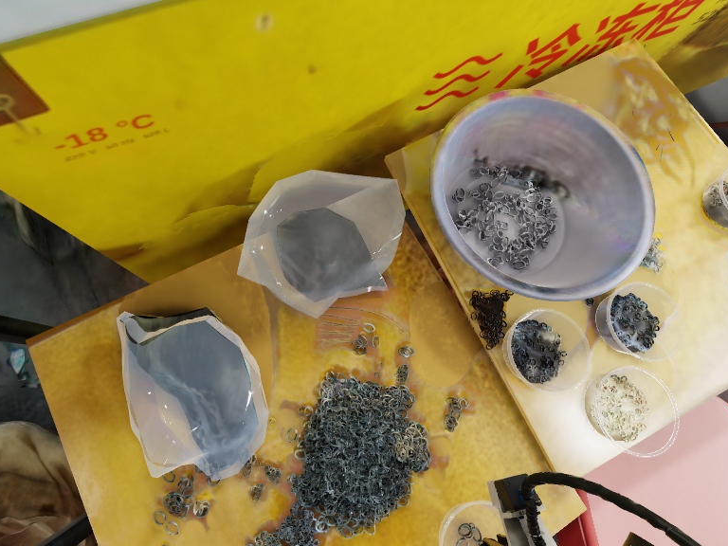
- In three-dimensional space, how far apart are the point at 633,227 and the point at 279,364?
- 52.3 cm
- Please determine how far apart the point at 174,146 and the point at 445,153 are.
- 35.0 cm
- does the camera sit more than 84 cm from the point at 370,306
- nope
- How far away from the viewer does the point at 47,264 sit?
- 98.0 cm
